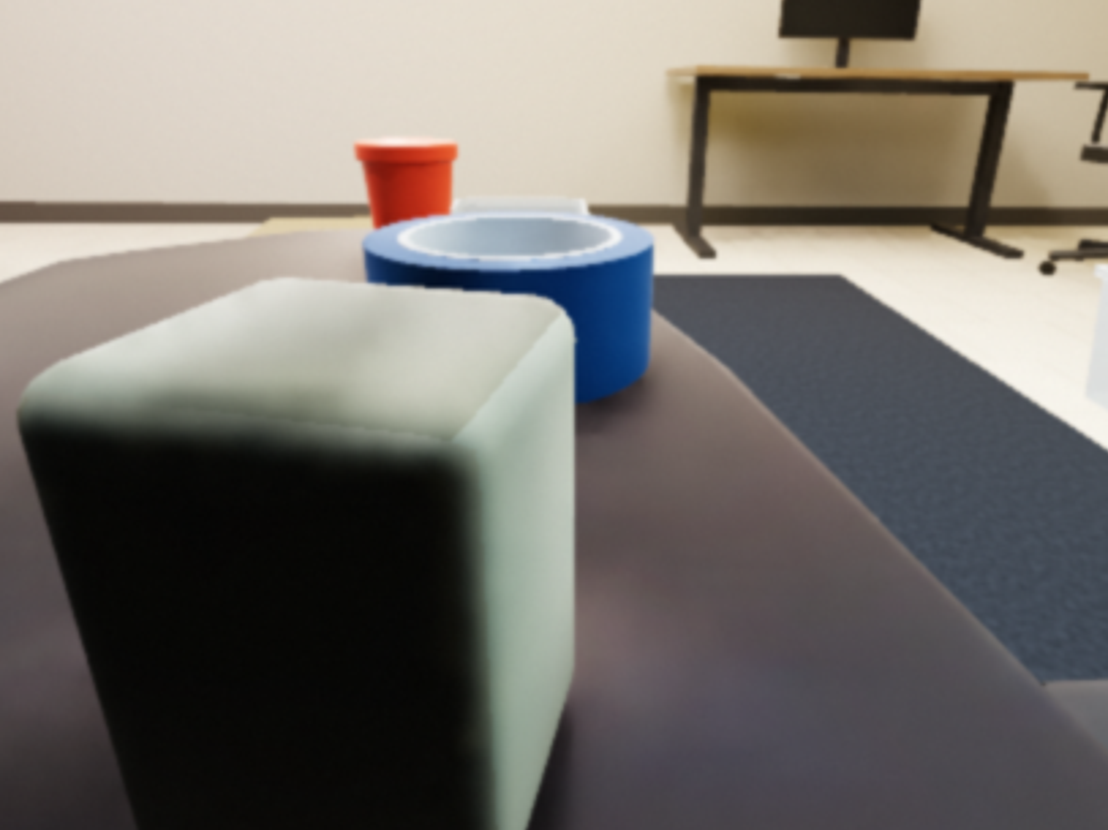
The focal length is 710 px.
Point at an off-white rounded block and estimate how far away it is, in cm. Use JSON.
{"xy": [227, 537], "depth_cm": 6.8}
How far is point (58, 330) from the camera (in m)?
0.290
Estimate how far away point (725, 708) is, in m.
0.119
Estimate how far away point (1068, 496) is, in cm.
121.9
